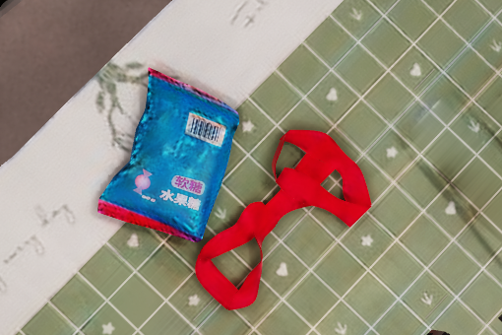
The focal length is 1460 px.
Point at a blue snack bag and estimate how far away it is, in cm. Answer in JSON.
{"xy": [181, 149], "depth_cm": 173.2}
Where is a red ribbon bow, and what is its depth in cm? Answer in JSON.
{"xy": [313, 171], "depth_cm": 176.9}
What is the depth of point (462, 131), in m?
1.804
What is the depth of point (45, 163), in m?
1.748
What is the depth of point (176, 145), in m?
1.732
